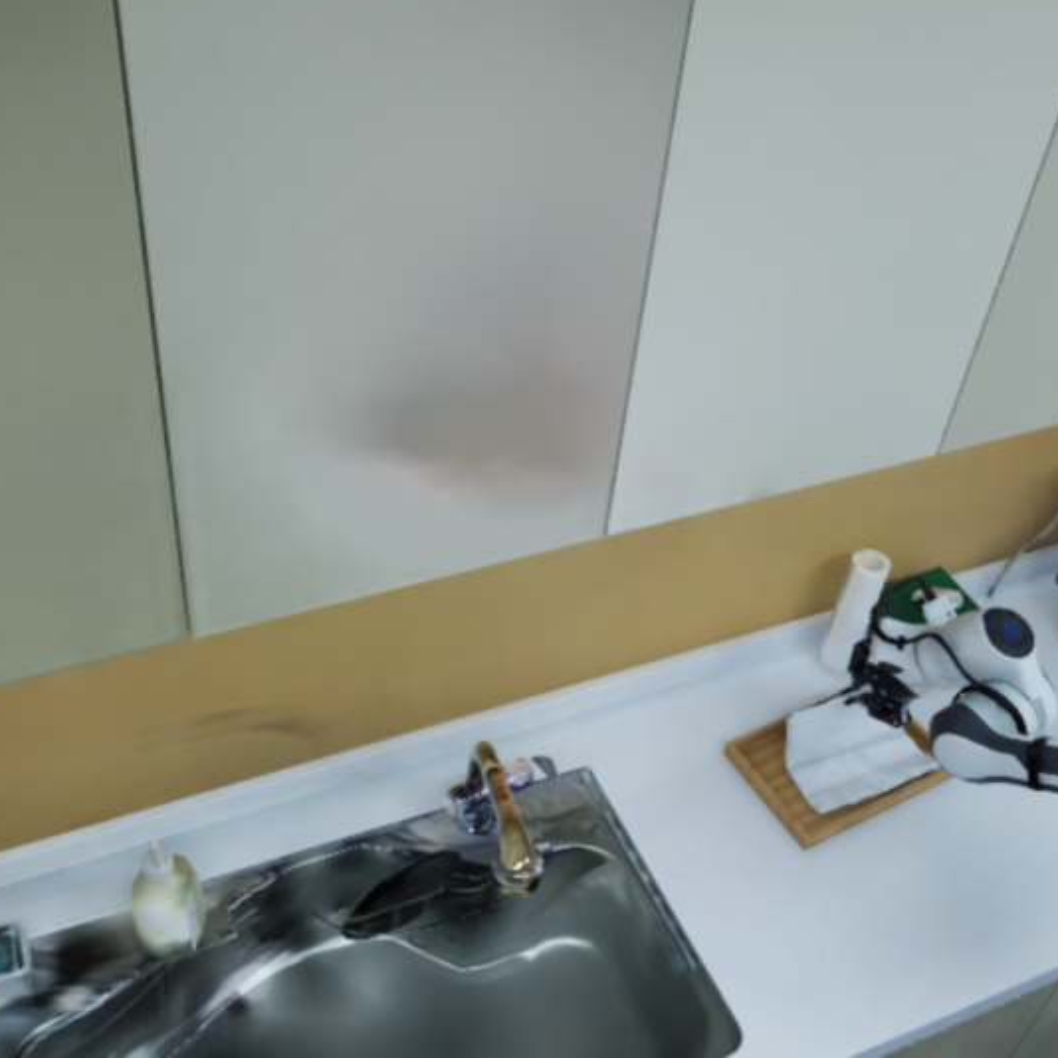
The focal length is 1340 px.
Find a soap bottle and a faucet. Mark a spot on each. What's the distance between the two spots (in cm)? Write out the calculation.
Soap bottle: pixel (157, 924), depth ≈ 163.5 cm
Faucet: pixel (466, 811), depth ≈ 181.7 cm
Gap in the image plane ≈ 38.3 cm
Depth gap = 181.7 - 163.5 = 18.2 cm
Distance = sqrt(gap in the image plane^2 + depth gap^2) = sqrt(38.3^2 + 18.2^2) = 42.4 cm
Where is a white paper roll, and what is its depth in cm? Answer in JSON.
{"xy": [868, 589], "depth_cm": 201.3}
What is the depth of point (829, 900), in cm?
181.2
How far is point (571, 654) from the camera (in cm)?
195.6
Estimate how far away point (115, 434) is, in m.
1.010
